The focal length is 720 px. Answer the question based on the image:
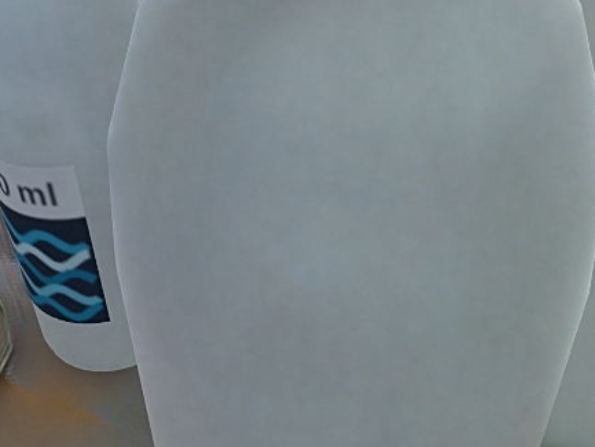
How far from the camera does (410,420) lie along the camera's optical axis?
0.094 m

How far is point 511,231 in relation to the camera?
0.083 metres

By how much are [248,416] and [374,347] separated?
2.2 cm

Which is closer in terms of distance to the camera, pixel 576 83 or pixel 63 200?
pixel 576 83

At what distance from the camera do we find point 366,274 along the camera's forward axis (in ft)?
0.265

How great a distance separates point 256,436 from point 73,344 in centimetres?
26.1

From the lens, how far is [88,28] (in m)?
0.241

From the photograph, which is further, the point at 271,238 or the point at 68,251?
the point at 68,251

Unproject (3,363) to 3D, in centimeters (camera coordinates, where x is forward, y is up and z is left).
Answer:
(35.8, -7.1, 14.8)

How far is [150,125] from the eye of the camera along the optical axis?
86 mm

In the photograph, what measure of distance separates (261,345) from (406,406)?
0.019 meters

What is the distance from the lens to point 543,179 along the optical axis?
84 millimetres

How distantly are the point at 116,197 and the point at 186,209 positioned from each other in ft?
0.058

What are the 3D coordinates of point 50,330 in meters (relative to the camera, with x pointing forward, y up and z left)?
(0.342, -0.052, 0.119)

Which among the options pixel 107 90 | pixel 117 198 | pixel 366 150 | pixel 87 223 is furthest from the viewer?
pixel 87 223

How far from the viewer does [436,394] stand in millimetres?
92

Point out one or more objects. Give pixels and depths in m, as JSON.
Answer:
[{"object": "white plastic bottle", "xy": [318, 98], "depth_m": 0.074}]

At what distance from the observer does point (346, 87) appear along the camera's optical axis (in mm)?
74
